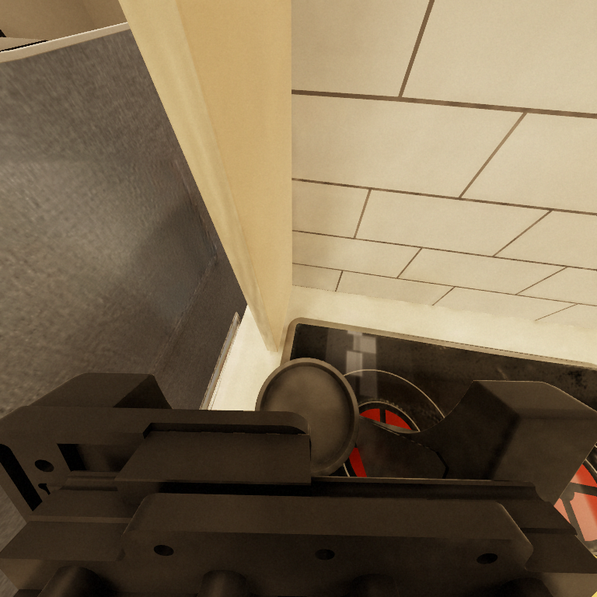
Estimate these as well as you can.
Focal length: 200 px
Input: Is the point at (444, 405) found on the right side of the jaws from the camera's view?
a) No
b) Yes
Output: b) Yes
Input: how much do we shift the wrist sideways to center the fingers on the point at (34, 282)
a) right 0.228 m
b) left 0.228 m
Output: b) left 0.228 m
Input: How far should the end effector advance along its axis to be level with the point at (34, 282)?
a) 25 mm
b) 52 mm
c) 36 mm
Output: b) 52 mm
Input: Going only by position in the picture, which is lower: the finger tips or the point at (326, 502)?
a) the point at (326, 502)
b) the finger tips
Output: a) the point at (326, 502)
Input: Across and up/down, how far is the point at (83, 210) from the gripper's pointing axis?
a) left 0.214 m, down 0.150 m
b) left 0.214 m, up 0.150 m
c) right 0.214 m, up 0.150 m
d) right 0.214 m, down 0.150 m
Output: b) left 0.214 m, up 0.150 m
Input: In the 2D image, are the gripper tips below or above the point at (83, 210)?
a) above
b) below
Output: b) below
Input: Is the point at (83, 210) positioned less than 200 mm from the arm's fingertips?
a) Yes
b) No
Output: b) No
